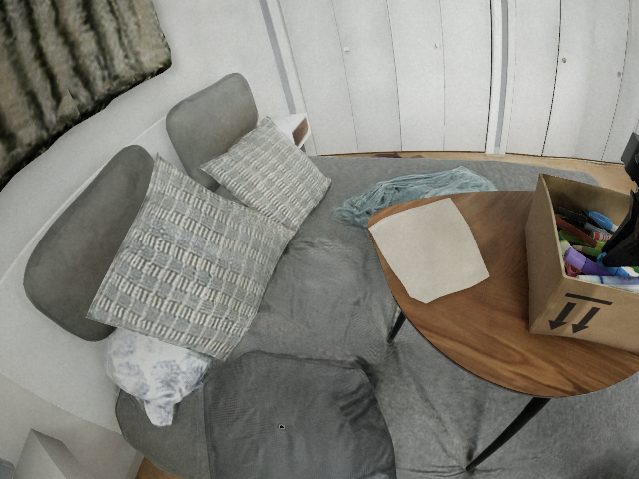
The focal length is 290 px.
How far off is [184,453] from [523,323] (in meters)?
0.913

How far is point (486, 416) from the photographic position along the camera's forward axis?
56.2 centimetres

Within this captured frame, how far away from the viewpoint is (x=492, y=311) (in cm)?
31.3

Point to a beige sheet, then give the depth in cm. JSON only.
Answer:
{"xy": [421, 264], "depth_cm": 39.3}

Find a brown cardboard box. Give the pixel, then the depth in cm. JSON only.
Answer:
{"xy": [596, 307], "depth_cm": 20.2}

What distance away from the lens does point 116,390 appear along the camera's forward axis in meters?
0.826

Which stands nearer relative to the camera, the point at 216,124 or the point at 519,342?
the point at 519,342

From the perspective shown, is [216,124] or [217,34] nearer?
[216,124]

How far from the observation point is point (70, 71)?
0.610 meters

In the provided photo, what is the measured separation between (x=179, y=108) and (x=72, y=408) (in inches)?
46.50

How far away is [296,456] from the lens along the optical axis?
0.560 meters

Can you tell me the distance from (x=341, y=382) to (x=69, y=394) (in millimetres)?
912

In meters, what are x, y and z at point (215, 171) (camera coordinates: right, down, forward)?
(-0.406, -0.266, 1.072)

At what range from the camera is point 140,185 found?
30.82 inches

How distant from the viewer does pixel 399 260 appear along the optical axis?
407mm

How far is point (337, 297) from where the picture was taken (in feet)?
3.033

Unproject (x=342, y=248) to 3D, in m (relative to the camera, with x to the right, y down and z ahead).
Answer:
(0.085, 0.034, 1.057)

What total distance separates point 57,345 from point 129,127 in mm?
854
